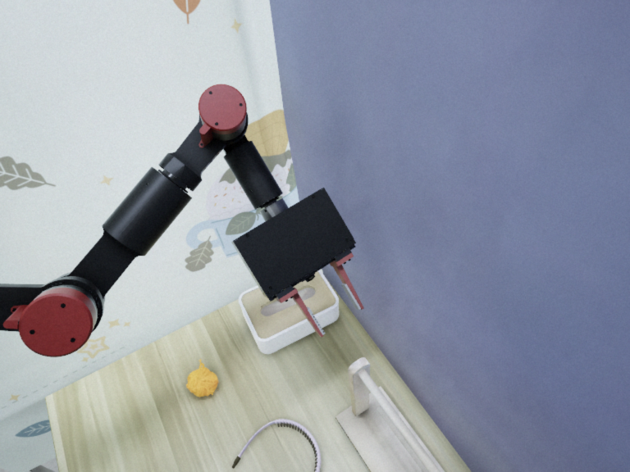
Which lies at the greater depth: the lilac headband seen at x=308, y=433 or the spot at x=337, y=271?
The lilac headband seen at x=308, y=433
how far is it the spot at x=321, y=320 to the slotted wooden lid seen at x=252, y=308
14.1 centimetres
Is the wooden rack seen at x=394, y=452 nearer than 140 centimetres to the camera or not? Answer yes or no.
Yes
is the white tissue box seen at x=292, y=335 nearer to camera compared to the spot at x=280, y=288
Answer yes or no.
No
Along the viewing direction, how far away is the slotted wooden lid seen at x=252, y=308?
89.4 centimetres
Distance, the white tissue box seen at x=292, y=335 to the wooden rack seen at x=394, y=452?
27.9 centimetres
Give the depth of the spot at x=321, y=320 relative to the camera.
89.5 centimetres
